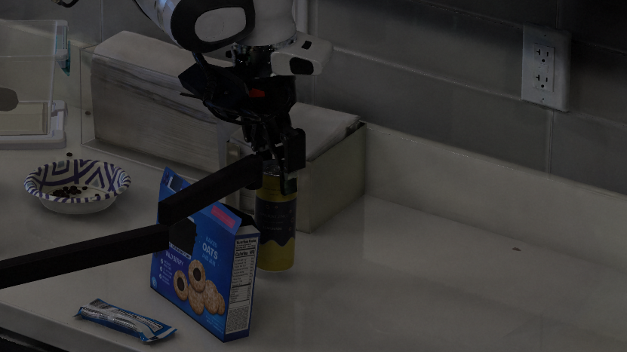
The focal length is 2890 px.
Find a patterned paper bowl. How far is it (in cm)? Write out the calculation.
Location: (39, 181)
Endpoints: (24, 186), (129, 186)
Size in pixels = 129 - 24 = 105 px
Physical size ≈ 14.8 cm
Depth = focal length * physical size / size in pixels = 2890 * 14.8 / 105 = 407.4 cm
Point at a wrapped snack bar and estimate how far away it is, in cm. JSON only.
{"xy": [106, 311], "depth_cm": 377.7}
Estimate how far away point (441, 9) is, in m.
4.02
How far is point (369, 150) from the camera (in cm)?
415.9
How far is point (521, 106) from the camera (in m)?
4.00
